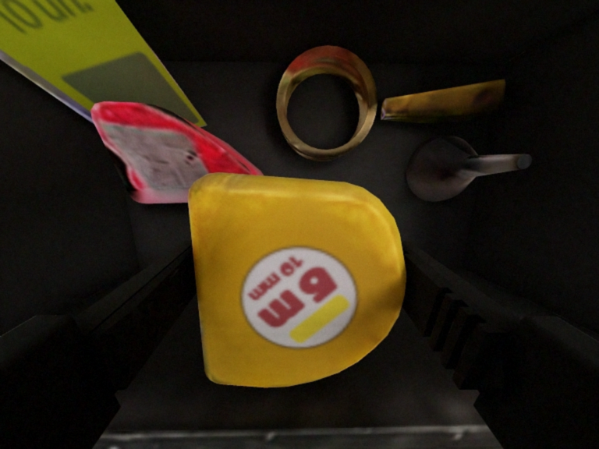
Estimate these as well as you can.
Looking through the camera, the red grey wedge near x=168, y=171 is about 14 cm away.
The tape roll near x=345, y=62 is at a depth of 15 cm.
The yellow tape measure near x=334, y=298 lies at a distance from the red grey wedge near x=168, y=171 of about 15 cm.
